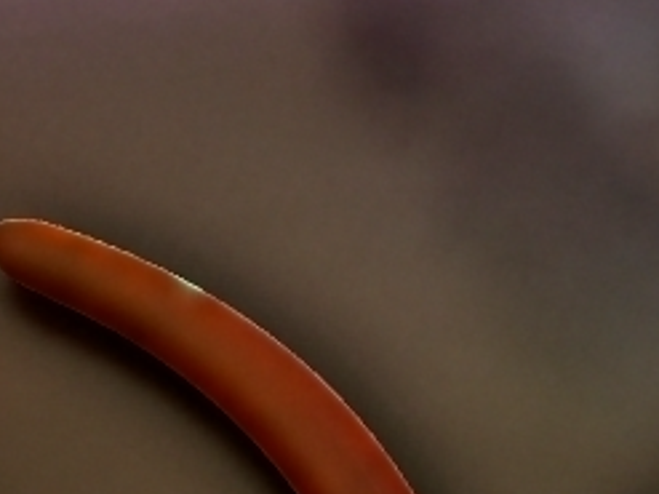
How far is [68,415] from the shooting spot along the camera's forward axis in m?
0.177

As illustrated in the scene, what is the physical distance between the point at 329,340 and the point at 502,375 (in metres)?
0.020

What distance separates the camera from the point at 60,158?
0.193m

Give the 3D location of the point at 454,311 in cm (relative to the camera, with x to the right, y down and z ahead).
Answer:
(1.4, 0.7, 18.3)

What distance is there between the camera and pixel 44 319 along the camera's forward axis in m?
0.182

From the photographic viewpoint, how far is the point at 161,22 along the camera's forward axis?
0.663 ft

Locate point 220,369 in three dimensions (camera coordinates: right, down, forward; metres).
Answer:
(-0.012, 0.013, 0.169)

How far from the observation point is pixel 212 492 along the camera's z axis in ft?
0.566

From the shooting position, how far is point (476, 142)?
193mm

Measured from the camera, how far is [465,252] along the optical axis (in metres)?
0.186

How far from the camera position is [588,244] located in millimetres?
187

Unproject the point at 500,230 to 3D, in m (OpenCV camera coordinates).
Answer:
(0.020, -0.002, 0.188)

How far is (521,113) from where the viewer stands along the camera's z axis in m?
0.195
